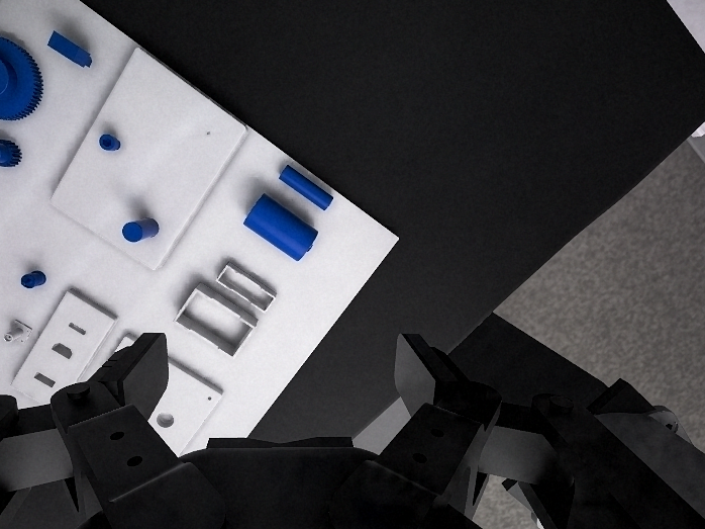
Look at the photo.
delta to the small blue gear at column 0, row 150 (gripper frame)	23.2 cm to the left, 8.6 cm up, 20.0 cm forward
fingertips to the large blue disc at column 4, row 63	33.4 cm
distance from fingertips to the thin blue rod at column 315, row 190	21.1 cm
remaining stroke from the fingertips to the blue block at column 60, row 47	19.4 cm
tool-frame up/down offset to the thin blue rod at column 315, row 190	5.4 cm up
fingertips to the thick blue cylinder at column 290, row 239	18.4 cm
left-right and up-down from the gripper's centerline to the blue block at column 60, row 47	17.0 cm to the left, 16.1 cm up
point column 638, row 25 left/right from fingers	30.4 cm to the right
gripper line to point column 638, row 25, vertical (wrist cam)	19.1 cm up
